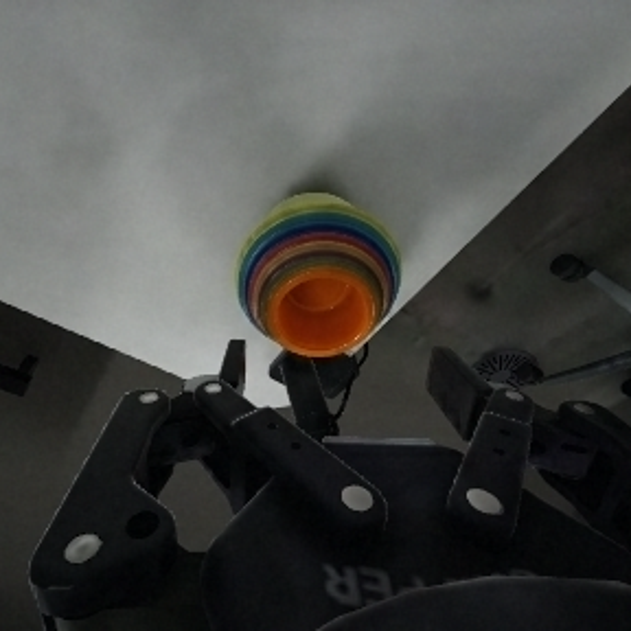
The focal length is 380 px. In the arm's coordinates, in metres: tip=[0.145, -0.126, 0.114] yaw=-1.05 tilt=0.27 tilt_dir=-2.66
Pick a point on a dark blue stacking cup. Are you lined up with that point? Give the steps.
Dark blue stacking cup: pixel (259, 257)
Where the gripper would land: (326, 306)
Gap right in the picture ≈ -0.036 m
Gap up in the picture ≈ 0.033 m
Picture right, in the arm's axes = (cos(yaw), sin(yaw)) = (cos(-1.05), sin(-1.05)) = (0.498, -0.867)
Picture up, in the arm's axes = (-sin(yaw), cos(yaw)) = (0.867, 0.498)
Move = gap right × picture right + gap up × picture up = -0.036 × (0.498, -0.867) + 0.033 × (0.867, 0.498) = (0.011, 0.048) m
Target = tip + move = (0.145, -0.126) + (0.011, 0.048) = (0.156, -0.078) m
Length of the move = √(0.011² + 0.048²) = 0.049 m
Lined up (within 0.02 m)? 0.049 ≥ 0.02, so no
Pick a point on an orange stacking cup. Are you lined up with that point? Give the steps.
Orange stacking cup: pixel (336, 310)
Where the gripper would land: (326, 306)
Gap right in the picture ≈ 0.005 m
Gap up in the picture ≈ -0.001 m
Picture right, in the arm's axes = (cos(yaw), sin(yaw)) = (cos(-1.05), sin(-1.05)) = (0.498, -0.867)
Picture up, in the arm's axes = (-sin(yaw), cos(yaw)) = (0.867, 0.498)
Move = gap right × picture right + gap up × picture up = 0.005 × (0.498, -0.867) + (-0.001) × (0.867, 0.498) = (0.002, -0.005) m
Target = tip + move = (0.145, -0.126) + (0.002, -0.005) = (0.147, -0.131) m
Length of the move = √(0.002² + (-0.005)²) = 0.005 m
Lined up (within 0.02 m)? 0.005 < 0.02, so yes
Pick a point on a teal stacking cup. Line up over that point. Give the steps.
Teal stacking cup: pixel (323, 215)
Where the gripper would land: (326, 306)
Gap right in the picture ≈ -0.008 m
Gap up in the picture ≈ 0.053 m
Picture right, in the arm's axes = (cos(yaw), sin(yaw)) = (cos(-1.05), sin(-1.05)) = (0.498, -0.867)
Picture up, in the arm's axes = (-sin(yaw), cos(yaw)) = (0.867, 0.498)
Move = gap right × picture right + gap up × picture up = -0.008 × (0.498, -0.867) + 0.053 × (0.867, 0.498) = (0.042, 0.033) m
Target = tip + move = (0.145, -0.126) + (0.042, 0.033) = (0.187, -0.093) m
Length of the move = √(0.042² + 0.033²) = 0.053 m
Lined up before moving (within 0.02 m)? 0.053 ≥ 0.02, so no
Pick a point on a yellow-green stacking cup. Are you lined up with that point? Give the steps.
Yellow-green stacking cup: pixel (294, 211)
Where the gripper would land: (326, 306)
Gap right in the picture ≈ -0.021 m
Gap up in the picture ≈ 0.052 m
Picture right, in the arm's axes = (cos(yaw), sin(yaw)) = (cos(-1.05), sin(-1.05)) = (0.498, -0.867)
Picture up, in the arm's axes = (-sin(yaw), cos(yaw)) = (0.867, 0.498)
Move = gap right × picture right + gap up × picture up = -0.021 × (0.498, -0.867) + 0.052 × (0.867, 0.498) = (0.035, 0.044) m
Target = tip + move = (0.145, -0.126) + (0.035, 0.044) = (0.180, -0.082) m
Length of the move = √(0.035² + 0.044²) = 0.056 m
Lined up (within 0.02 m)? 0.056 ≥ 0.02, so no
